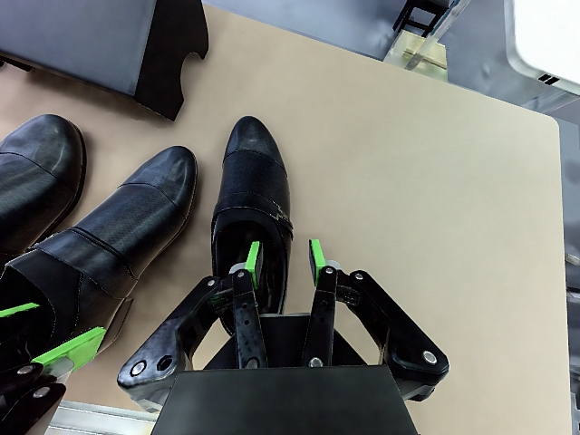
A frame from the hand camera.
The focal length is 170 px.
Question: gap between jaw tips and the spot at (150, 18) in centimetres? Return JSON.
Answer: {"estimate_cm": 28.4}

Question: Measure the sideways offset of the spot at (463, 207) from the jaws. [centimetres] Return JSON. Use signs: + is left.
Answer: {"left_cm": -30.5}

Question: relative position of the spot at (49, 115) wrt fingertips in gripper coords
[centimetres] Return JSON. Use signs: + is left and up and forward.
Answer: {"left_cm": 28.7, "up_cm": 12.0, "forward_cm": 11.2}

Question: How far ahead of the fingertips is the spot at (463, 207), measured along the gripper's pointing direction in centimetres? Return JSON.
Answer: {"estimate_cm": 12.6}

